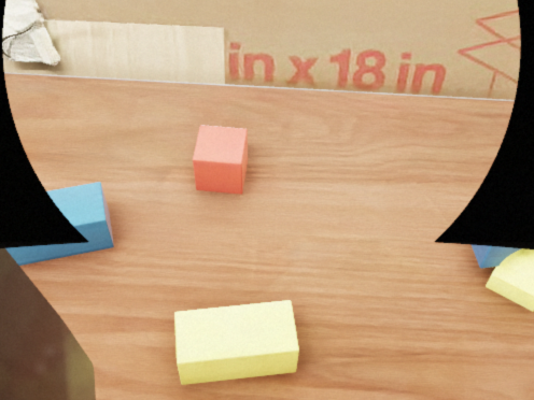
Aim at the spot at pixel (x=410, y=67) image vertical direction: Up
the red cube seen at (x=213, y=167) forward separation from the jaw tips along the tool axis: 31 centimetres
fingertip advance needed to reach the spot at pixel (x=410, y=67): 41 centimetres
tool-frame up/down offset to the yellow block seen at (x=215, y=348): 9 centimetres down
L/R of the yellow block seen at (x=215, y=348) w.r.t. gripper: Left
